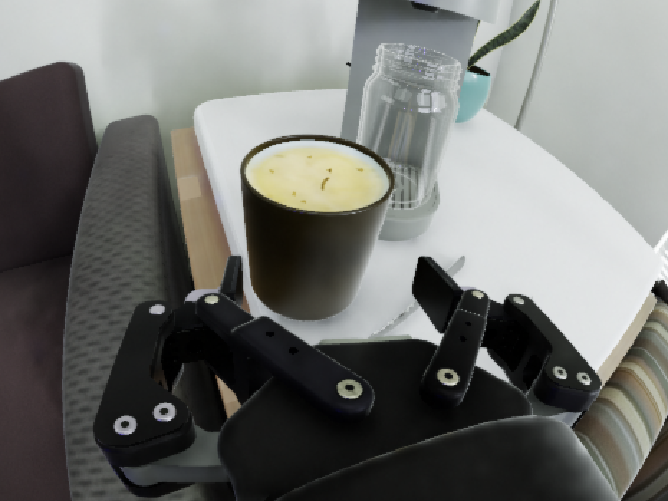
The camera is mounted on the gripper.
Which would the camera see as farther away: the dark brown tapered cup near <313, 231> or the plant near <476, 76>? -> The plant is further.
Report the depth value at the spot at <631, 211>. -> Close to 66.9 centimeters.
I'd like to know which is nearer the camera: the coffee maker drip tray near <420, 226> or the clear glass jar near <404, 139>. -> The clear glass jar is nearer.
